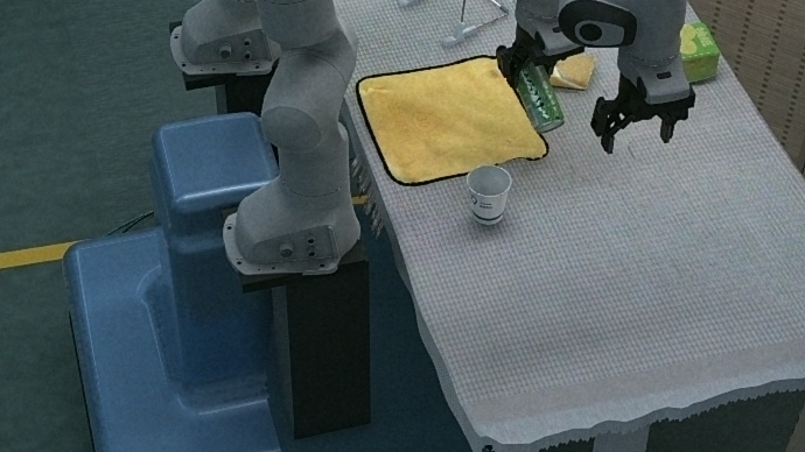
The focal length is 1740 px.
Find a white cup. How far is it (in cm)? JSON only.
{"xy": [490, 193], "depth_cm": 292.6}
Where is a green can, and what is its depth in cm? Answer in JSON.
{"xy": [534, 100], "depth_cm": 296.2}
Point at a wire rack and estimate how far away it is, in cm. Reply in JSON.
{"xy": [461, 35], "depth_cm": 323.4}
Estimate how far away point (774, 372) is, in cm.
268.4
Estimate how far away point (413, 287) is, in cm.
280.8
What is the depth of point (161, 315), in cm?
330.0
